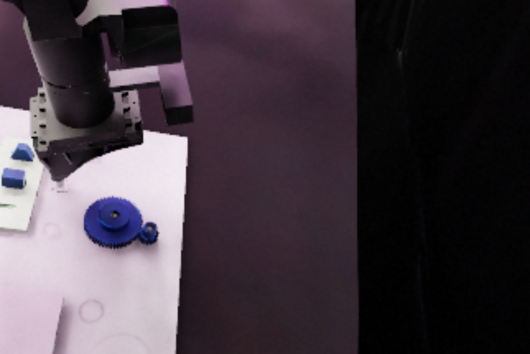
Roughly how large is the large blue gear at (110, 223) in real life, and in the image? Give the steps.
True size ≈ 6.1 cm
Endpoints: (83, 223), (142, 223)
Size in the image = 142 - 83 = 59 px
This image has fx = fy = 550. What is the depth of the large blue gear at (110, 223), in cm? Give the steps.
Distance from the camera = focal length * true size / size in the image = 550 * 6.1 / 59 = 56.9 cm
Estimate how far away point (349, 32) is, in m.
1.009
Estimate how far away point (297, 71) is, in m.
0.887
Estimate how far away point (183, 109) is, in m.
0.496
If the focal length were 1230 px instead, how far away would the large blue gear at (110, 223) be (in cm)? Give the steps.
Distance from the camera = focal length * true size / size in the image = 1230 * 6.1 / 59 = 127.2 cm
